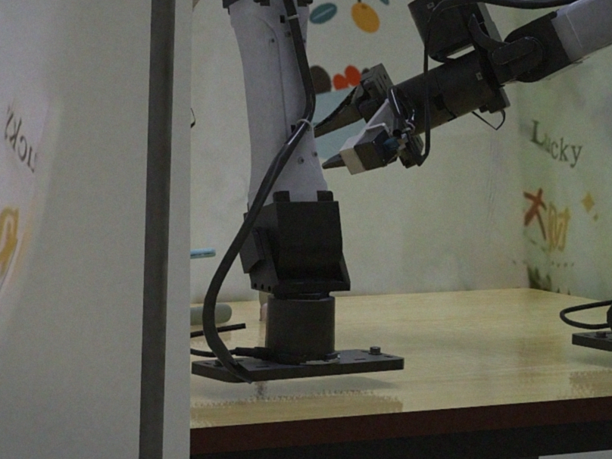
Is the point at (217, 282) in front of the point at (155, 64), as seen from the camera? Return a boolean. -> false
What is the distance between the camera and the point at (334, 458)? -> The range from the camera to the point at (334, 458) is 235 cm.
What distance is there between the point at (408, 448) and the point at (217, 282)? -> The real-world distance between the point at (408, 448) and the point at (217, 282) is approximately 23 cm.
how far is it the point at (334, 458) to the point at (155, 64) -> The distance from the point at (334, 458) to the point at (155, 64) is 51 cm.
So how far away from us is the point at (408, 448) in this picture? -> Relative to the camera, the point at (408, 448) sits at a depth of 240 cm.
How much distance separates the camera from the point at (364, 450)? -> Seen from the camera, the point at (364, 450) lies at a depth of 237 cm.
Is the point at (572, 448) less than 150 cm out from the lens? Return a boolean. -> false
